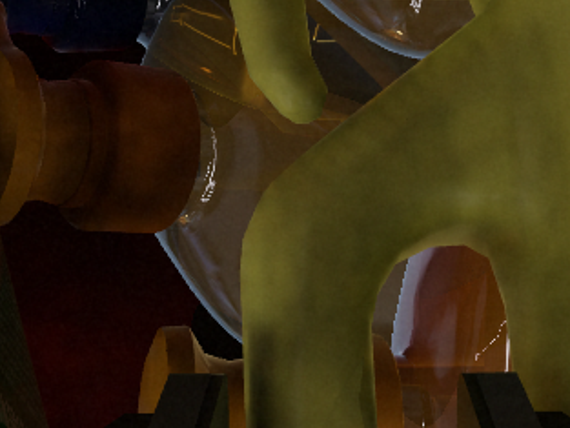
camera range to the spot at <299, 359>:
6.1 in
the spot at <215, 352> camera depth:
13.9 in
the spot at <312, 112> depth:
6.6 in
